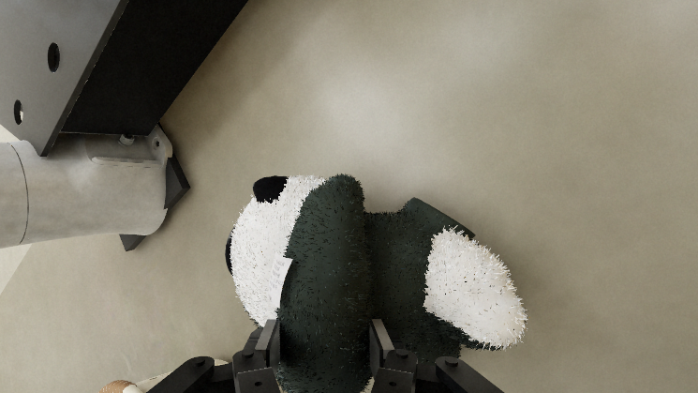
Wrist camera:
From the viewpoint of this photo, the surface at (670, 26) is 8.0 inches away.
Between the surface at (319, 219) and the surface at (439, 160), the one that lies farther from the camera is the surface at (439, 160).
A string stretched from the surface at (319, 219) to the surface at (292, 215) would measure 1.1 inches.
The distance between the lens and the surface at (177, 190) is 15.9 inches.
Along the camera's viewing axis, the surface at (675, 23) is 7.9 inches out.
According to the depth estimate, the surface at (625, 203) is 8.7 inches from the camera.
